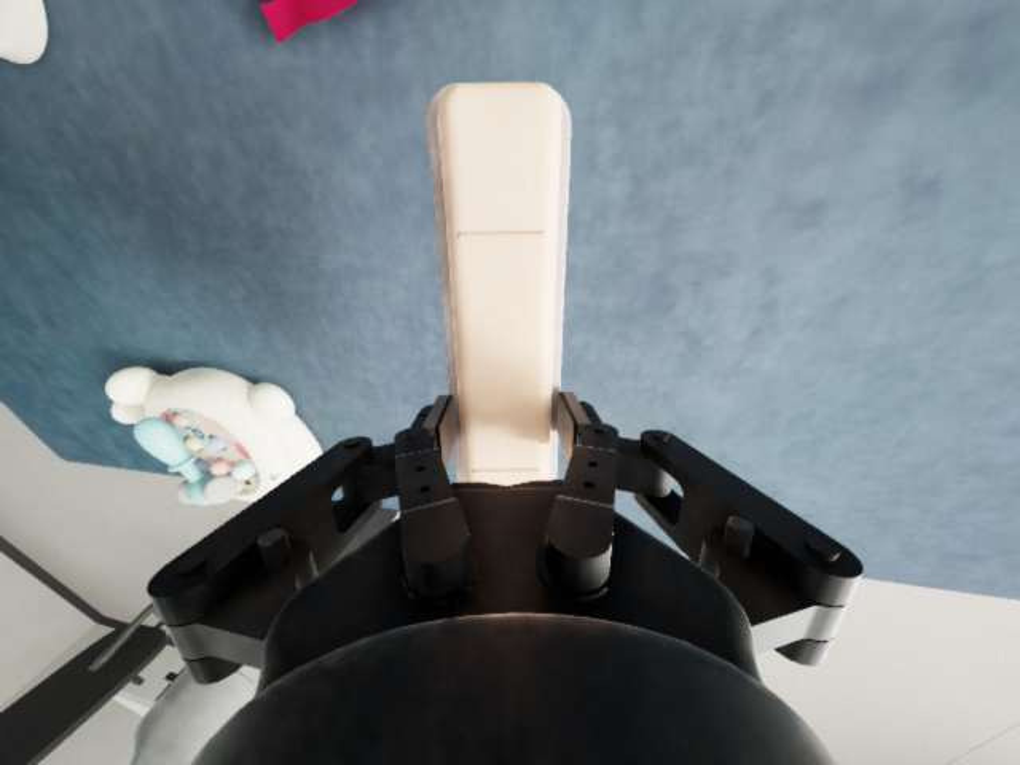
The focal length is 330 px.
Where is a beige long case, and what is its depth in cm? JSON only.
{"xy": [496, 196], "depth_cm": 11.3}
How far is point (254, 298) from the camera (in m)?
0.34
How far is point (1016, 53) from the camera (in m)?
0.16
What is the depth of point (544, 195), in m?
0.11
